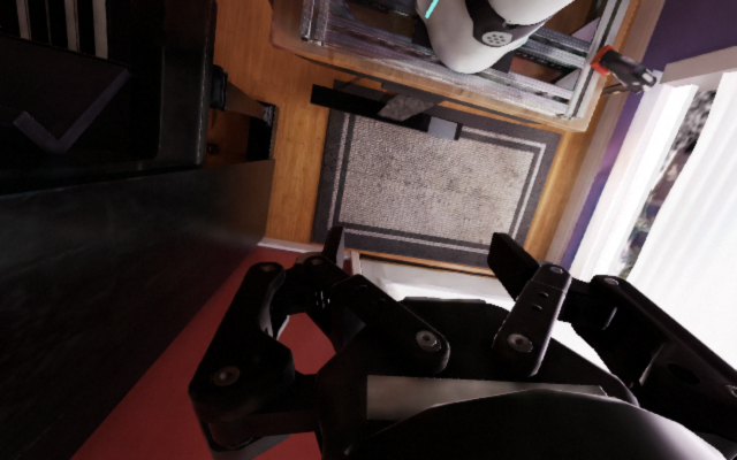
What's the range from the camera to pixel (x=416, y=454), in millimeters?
37 mm
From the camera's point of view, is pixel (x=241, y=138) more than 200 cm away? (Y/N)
N
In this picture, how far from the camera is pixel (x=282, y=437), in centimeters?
7.6 cm
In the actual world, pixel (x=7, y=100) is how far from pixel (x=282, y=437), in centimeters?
56.5 cm
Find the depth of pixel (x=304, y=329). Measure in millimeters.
766 mm
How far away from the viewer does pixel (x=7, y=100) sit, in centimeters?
35.2 cm
